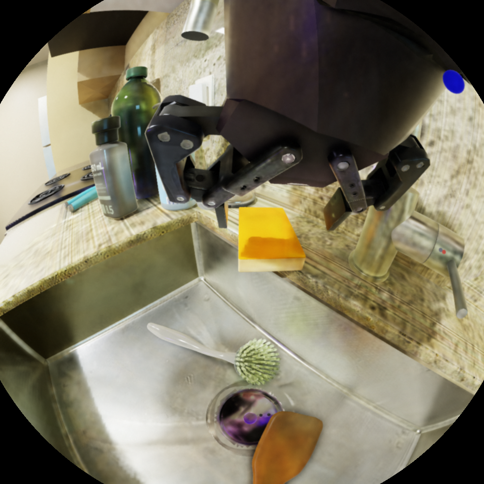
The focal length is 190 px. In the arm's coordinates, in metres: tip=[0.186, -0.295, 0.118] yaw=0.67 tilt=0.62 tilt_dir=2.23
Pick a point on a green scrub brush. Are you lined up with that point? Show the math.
Green scrub brush: at (248, 356)
Where the gripper would land if lowered vertically: (271, 251)
Gap right in the image ~ -0.016 m
Gap up in the image ~ -0.043 m
Image right, in the arm's axes = (cos(yaw), sin(yaw)) = (cos(0.67), sin(0.67)) = (0.784, 0.621)
Image up, in the arm's axes = (-sin(yaw), cos(yaw)) = (-0.621, 0.784)
Move = gap right * image right + gap up * image up = -0.016 * (0.784, 0.621) + (-0.043) * (-0.621, 0.784) = (0.014, -0.044) m
New position = tip + move = (0.186, -0.295) + (0.014, -0.044) = (0.200, -0.339) m
Distance to move = sqrt(0.014**2 + (-0.044)**2) = 0.046 m
Lined up (within 0.02 m)? 0.046 >= 0.02, so no
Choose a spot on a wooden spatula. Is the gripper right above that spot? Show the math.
Wooden spatula: at (289, 451)
Where the gripper would land if lowered vertically: (271, 251)
Gap right in the image ~ 0.033 m
Gap up in the image ~ -0.191 m
Image right, in the arm's axes = (cos(yaw), sin(yaw)) = (cos(0.67), sin(0.67)) = (0.784, 0.621)
Image up, in the arm's axes = (-sin(yaw), cos(yaw)) = (-0.621, 0.784)
Move = gap right * image right + gap up * image up = 0.033 * (0.784, 0.621) + (-0.191) * (-0.621, 0.784) = (0.144, -0.129) m
New position = tip + move = (0.186, -0.295) + (0.144, -0.129) = (0.330, -0.424) m
Distance to move = sqrt(0.144**2 + (-0.129)**2) = 0.193 m
Lined up (within 0.02 m)? 0.193 >= 0.02, so no
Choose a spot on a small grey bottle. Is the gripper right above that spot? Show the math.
Small grey bottle: at (119, 178)
Where the gripper would land if lowered vertically: (271, 251)
Gap right in the image ~ -0.227 m
Gap up in the image ~ 0.114 m
Image right, in the arm's axes = (cos(yaw), sin(yaw)) = (cos(0.67), sin(0.67)) = (0.784, 0.621)
Image up, in the arm's axes = (-sin(yaw), cos(yaw)) = (-0.621, 0.784)
Move = gap right * image right + gap up * image up = -0.227 * (0.784, 0.621) + 0.114 * (-0.621, 0.784) = (-0.249, -0.052) m
New position = tip + move = (0.186, -0.295) + (-0.249, -0.052) = (-0.063, -0.347) m
Distance to move = sqrt((-0.249)**2 + (-0.052)**2) = 0.254 m
Lined up (within 0.02 m)? 0.254 >= 0.02, so no
